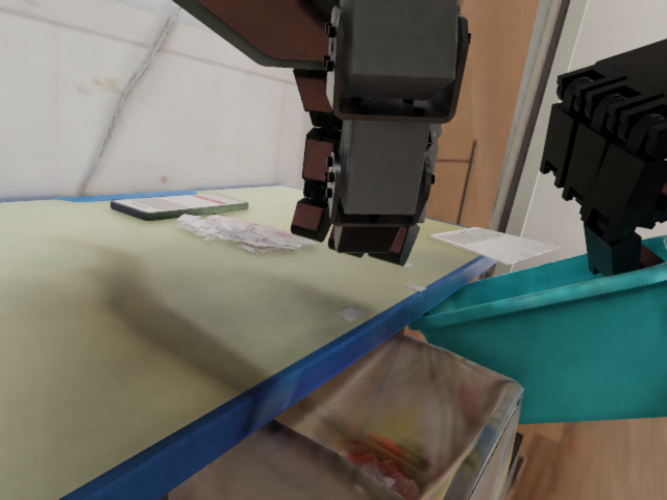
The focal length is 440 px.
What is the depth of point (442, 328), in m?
0.37
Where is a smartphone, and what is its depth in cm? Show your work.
Location: (198, 205)
Endpoints: (118, 211), (247, 202)
Apparent span = √((247 − 118)² + (211 − 202)²) = 129 px
Real span ≈ 16.6 cm
Depth = focal length × real span ÷ apparent span = 440 × 16.6 ÷ 129 = 56.6 cm
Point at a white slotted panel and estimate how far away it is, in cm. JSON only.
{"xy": [507, 244], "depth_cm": 59.4}
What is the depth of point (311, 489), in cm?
22.6
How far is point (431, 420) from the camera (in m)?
0.34
